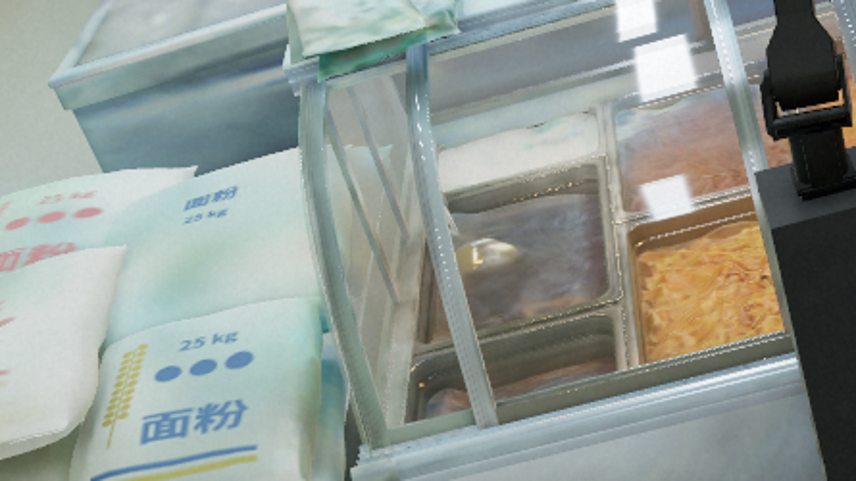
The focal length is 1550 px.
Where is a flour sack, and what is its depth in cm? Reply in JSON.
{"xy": [145, 464], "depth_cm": 198.6}
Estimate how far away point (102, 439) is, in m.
2.026
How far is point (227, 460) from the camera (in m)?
1.973
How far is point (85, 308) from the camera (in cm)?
217.7
